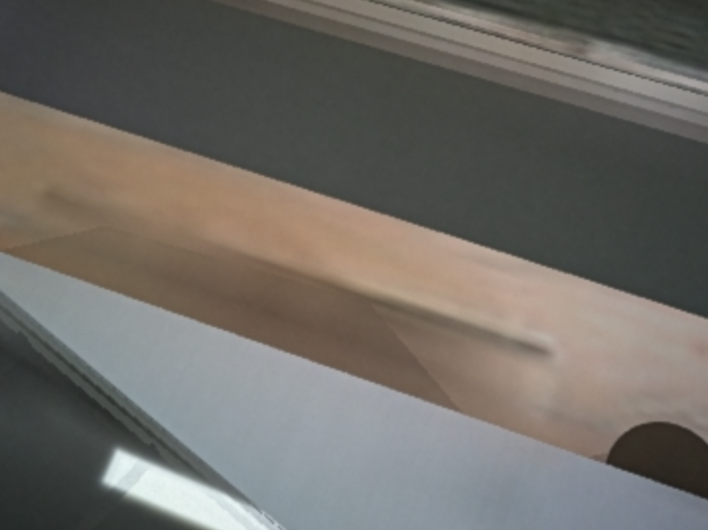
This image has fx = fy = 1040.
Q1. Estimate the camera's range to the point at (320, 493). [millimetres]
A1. 456 millimetres.

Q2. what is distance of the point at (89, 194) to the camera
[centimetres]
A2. 54.7 centimetres.

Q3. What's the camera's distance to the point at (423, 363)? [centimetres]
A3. 50.6 centimetres.

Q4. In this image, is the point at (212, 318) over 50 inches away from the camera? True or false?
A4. False.

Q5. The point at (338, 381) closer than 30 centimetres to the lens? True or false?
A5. False.

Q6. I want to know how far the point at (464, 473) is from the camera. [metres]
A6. 0.461 metres.

